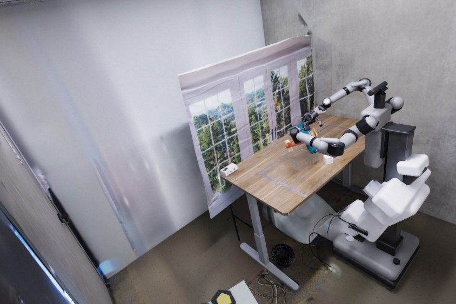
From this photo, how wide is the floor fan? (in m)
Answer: 0.21
